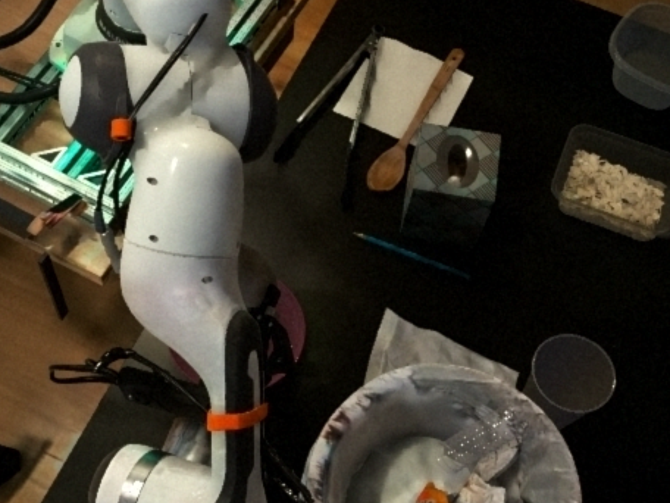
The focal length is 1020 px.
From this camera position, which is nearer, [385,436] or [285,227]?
[385,436]

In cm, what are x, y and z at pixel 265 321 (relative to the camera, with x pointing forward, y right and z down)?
(115.9, -8.0, 8.0)

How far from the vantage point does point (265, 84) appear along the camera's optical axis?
102.0 cm

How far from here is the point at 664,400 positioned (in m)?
1.384

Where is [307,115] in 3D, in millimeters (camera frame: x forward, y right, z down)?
(1536, -41, -204)

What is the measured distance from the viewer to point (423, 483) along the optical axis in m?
1.108

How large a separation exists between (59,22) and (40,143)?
0.728 feet

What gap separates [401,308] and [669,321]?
0.377 m

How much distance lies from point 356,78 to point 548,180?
1.102 feet

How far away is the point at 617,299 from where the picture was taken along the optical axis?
1.453 metres

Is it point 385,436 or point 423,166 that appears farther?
point 423,166

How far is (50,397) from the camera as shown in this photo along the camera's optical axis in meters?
2.038

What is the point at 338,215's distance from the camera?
4.864 ft

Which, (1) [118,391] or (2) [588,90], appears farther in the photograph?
(2) [588,90]

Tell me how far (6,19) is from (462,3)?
0.728m

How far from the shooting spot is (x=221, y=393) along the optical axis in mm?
932

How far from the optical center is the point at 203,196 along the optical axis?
0.913 meters
